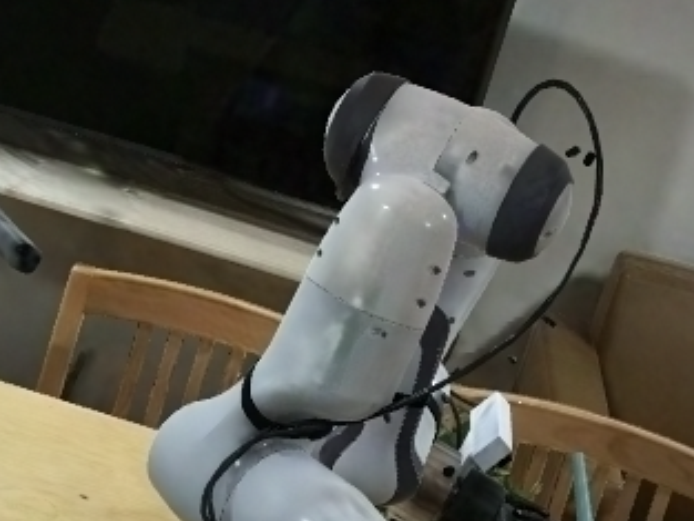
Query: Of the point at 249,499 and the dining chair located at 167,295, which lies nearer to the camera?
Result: point at 249,499
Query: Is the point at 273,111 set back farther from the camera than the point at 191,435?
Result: Yes.
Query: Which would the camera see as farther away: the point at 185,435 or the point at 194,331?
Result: point at 194,331
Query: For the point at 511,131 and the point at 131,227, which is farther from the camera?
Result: point at 131,227
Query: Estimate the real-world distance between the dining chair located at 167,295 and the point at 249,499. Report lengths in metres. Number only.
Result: 1.46
